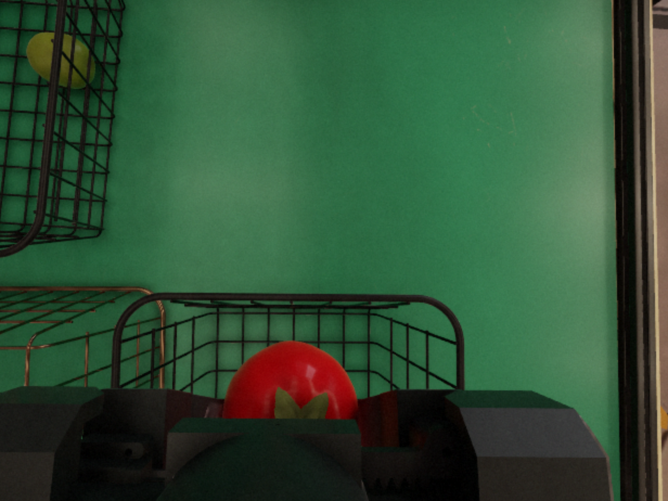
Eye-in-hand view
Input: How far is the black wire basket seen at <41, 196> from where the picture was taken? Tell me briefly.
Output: Around 19.2cm.
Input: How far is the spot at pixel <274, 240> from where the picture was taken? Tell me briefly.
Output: Around 32.9cm.
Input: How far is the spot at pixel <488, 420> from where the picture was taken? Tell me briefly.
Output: Around 9.6cm.
